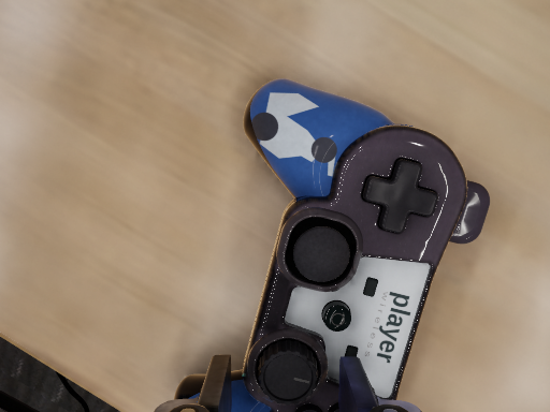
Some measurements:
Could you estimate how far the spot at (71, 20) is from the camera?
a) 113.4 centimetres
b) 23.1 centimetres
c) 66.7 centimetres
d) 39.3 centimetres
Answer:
b
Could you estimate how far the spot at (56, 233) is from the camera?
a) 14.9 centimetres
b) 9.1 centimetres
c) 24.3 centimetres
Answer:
c
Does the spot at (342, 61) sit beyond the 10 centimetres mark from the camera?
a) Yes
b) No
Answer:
a
